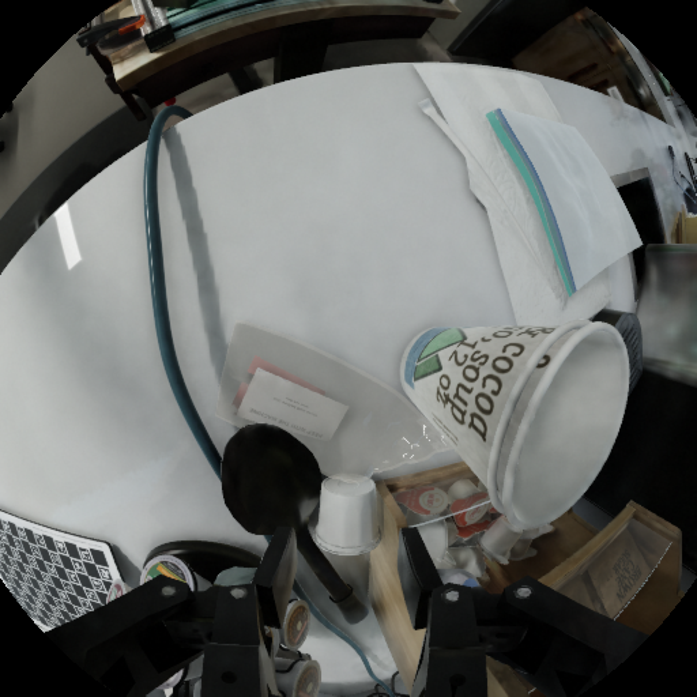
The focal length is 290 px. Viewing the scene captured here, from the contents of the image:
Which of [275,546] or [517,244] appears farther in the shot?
[517,244]

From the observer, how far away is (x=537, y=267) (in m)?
0.203

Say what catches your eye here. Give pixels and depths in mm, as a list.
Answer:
- black serving spoon [255,462]: 172 mm
- clear plastic bag [545,149]: 168 mm
- white coffee pod [346,522]: 161 mm
- paper cup [595,388]: 107 mm

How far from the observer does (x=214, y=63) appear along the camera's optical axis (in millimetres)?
256

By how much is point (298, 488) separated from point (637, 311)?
490mm

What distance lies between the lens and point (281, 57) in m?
0.305

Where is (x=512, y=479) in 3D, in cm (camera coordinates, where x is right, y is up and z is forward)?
(5.1, -4.1, 7.3)

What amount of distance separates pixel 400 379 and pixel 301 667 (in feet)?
0.732

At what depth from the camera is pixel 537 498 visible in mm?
102

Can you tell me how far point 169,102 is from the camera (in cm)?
30.3

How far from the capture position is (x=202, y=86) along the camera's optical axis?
0.746m

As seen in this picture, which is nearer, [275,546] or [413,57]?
[275,546]

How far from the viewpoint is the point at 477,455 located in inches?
3.81

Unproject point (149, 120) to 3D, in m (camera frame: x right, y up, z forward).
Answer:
(-0.828, 0.947, 0.715)

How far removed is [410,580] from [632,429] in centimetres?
33.3

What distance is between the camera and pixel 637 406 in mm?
216

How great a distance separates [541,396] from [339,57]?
61.79 inches

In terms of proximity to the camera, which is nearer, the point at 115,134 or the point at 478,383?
the point at 478,383
